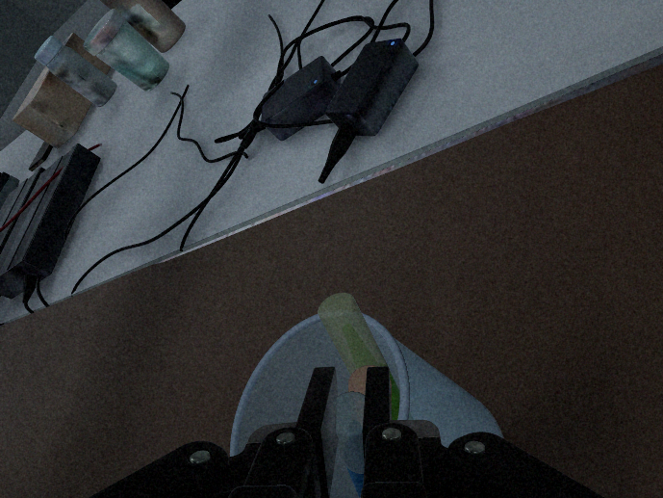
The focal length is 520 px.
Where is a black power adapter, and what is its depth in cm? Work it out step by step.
Position in the image: (390, 68)
Endpoints: (349, 125), (401, 39)
Size in pixels = √((401 − 349)² + (125 − 39)²) = 100 px
True size ≈ 8.2 cm
Distance from the camera = focal length × true size ÷ size in pixels = 520 × 8.2 ÷ 100 = 42.6 cm
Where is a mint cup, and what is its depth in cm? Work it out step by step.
Position in the image: (133, 57)
Endpoints: (114, 69), (142, 36)
Size in pixels = √((142 − 114)² + (69 − 36)²) = 43 px
True size ≈ 7.2 cm
Distance from the camera = focal length × true size ÷ size in pixels = 520 × 7.2 ÷ 43 = 87.1 cm
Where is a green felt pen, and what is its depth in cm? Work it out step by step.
Position in the image: (346, 316)
Endpoints: (333, 343), (368, 326)
Size in pixels = √((368 − 333)² + (343 − 326)²) = 39 px
True size ≈ 1.4 cm
Distance from the camera = focal length × true size ÷ size in pixels = 520 × 1.4 ÷ 39 = 18.7 cm
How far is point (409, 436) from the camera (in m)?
0.115
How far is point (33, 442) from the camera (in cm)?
54.9
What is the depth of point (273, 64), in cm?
64.9
